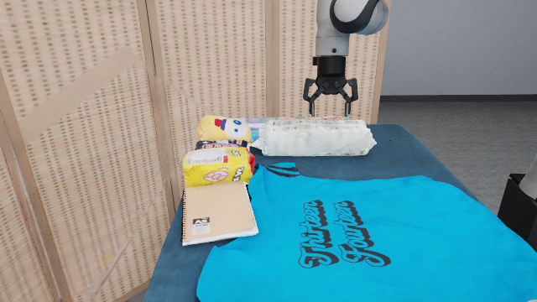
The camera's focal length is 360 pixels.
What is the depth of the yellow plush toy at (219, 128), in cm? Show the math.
Actual size ≈ 15.9 cm
Edges: (198, 126), (250, 133)
Apparent size = √((250 − 198)² + (133 − 126)²) = 52 px
Depth = focal length × actual size ÷ apparent size = 360 × 15.9 ÷ 52 = 110.1 cm
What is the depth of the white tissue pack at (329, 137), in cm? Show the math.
Actual size ≈ 33.5 cm
Edges: (258, 137), (372, 137)
Apparent size = 372 − 258 = 114 px
Depth = focal length × actual size ÷ apparent size = 360 × 33.5 ÷ 114 = 105.8 cm
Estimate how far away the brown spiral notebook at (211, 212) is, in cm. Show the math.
Actual size ≈ 15.1 cm
Edges: (182, 217), (251, 206)
Apparent size = √((251 − 182)² + (217 − 206)²) = 70 px
Depth = focal length × actual size ÷ apparent size = 360 × 15.1 ÷ 70 = 77.7 cm
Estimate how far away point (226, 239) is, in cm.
72.9
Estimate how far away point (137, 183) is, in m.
1.429
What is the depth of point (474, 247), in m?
0.695
